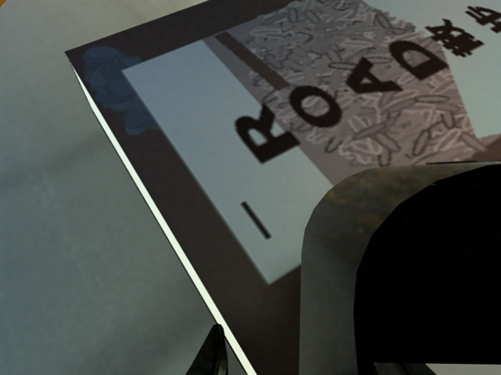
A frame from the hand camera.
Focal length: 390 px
Aligning with the spot at x=207, y=118. Lateral correction? Vertical correction?
a: right: 3.1 cm / up: 6.1 cm
b: right: 3.1 cm / down: 6.1 cm
c: left: 3.1 cm / up: 6.1 cm
d: left: 3.1 cm / down: 6.1 cm
c
To center the gripper on the spot at x=37, y=248, go left or right?
a: left
b: right
a
Operator here: in the gripper camera, should I jog up or down to aim at the spot at x=275, y=89?
a: down
b: up
b
Teleop check — nudging the hand 6 cm forward, would it still be short of the spot at x=207, y=118?
a: Yes
b: No
b
Estimate how far the spot at x=275, y=89 sits to the left or right of the gripper tips.
Left: 0.5 cm.
Along the approach axis only, how far from the fingertips to the spot at x=37, y=248?
a: 10.8 cm
b: 6.4 cm
a
